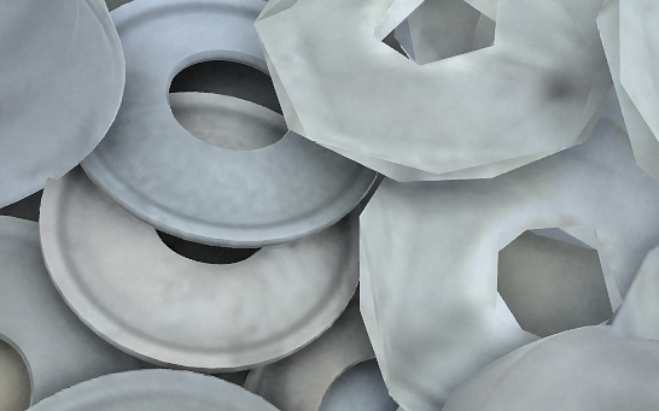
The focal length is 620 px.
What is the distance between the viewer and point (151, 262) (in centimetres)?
8.9

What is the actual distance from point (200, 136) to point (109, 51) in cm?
2.9

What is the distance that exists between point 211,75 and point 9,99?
3.6 cm

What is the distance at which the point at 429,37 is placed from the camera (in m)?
0.114

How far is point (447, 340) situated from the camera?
3.24 inches

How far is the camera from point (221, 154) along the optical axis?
0.322ft

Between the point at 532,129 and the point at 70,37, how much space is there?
0.218 ft

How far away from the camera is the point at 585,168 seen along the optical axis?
0.092m

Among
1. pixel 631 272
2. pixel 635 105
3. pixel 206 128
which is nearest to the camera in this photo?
pixel 635 105

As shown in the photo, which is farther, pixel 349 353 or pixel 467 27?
pixel 467 27

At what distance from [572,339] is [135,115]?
7.2cm

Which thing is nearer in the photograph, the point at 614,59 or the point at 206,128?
the point at 614,59

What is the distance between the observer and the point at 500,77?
86 millimetres

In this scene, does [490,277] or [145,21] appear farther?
[145,21]

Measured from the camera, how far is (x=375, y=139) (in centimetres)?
8.4

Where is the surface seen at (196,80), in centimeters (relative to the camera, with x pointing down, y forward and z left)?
(-2.4, 11.6, 2.5)

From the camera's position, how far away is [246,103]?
111mm

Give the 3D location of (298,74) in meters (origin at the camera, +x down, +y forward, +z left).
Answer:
(-0.019, 0.090, 0.005)

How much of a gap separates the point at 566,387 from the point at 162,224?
5.8 centimetres

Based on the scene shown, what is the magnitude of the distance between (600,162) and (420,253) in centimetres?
3.1

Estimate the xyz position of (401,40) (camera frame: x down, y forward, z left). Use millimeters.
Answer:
(-29, 111, -13)

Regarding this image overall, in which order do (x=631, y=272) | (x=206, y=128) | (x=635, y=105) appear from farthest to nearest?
(x=206, y=128)
(x=631, y=272)
(x=635, y=105)

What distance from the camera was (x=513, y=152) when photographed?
3.12 inches
